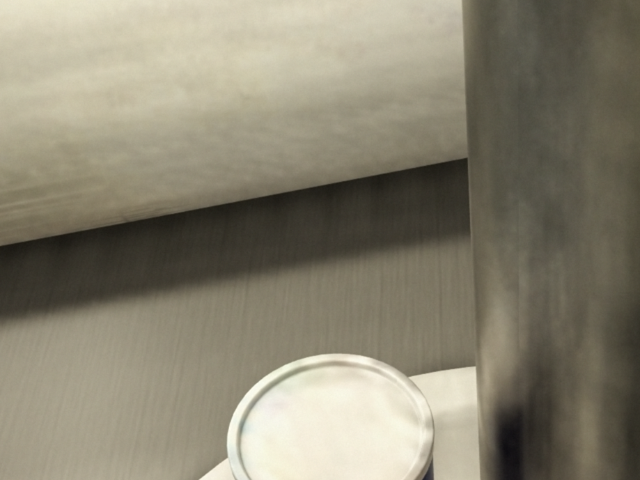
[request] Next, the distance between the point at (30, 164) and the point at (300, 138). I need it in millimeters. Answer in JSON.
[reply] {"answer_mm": 81}
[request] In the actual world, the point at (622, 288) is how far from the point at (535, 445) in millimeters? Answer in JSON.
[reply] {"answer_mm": 47}
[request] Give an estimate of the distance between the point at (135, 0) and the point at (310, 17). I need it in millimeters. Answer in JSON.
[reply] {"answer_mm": 51}
